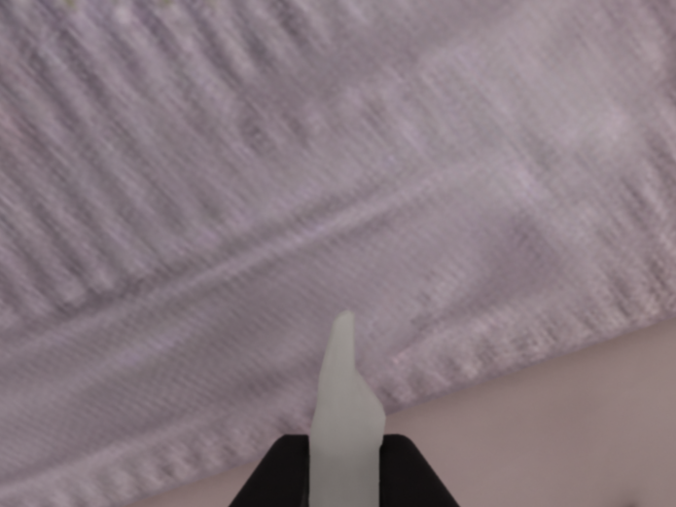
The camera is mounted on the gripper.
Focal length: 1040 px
**how far is the spot at (430, 195) from the spot at (386, 221) in real life**
Just about 0.006 meters.

**How much distance separates the camera from the spot at (92, 437)?**
0.140 meters from the camera.

**Roughly how far is the spot at (489, 142) from the spot at (92, 437) in the actual scene?**
I get 0.066 meters.

**what is distance between the spot at (27, 176) and the spot at (589, 391)**
Roughly 0.084 meters.

**what depth is the spot at (27, 176) at**
The depth is 0.122 meters.

**The spot at (589, 391) vs the spot at (337, 54): how much deeper into the scene is the first?**
The gap is 0.036 meters.

**Let me know the depth of the spot at (386, 221).**
0.124 meters or so.

**Work out how far the spot at (430, 195) is from the camera's viewpoint.**
Estimated at 0.123 meters.

